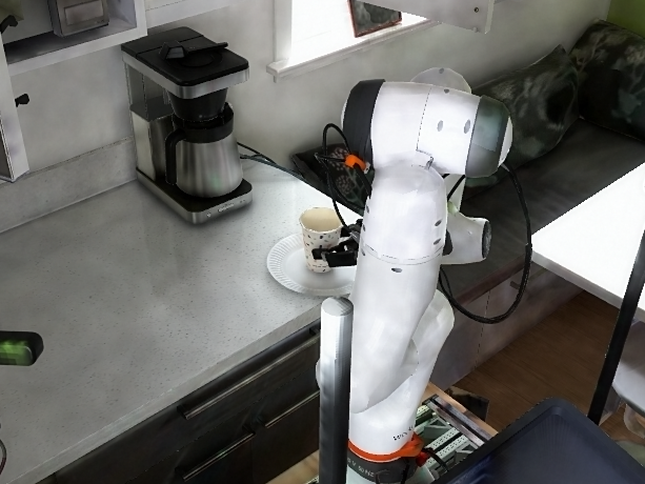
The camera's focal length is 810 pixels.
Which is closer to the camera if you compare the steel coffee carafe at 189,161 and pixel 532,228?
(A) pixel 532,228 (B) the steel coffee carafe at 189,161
(B) the steel coffee carafe at 189,161
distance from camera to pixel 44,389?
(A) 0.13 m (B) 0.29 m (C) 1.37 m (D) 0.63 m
(C) 1.37 m
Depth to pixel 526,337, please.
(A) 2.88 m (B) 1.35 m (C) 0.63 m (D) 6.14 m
(A) 2.88 m
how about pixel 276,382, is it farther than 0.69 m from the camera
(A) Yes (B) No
(A) Yes
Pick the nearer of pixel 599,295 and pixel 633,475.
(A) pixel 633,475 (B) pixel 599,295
(A) pixel 633,475
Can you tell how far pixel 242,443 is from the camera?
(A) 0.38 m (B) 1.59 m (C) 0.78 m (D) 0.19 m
(B) 1.59 m
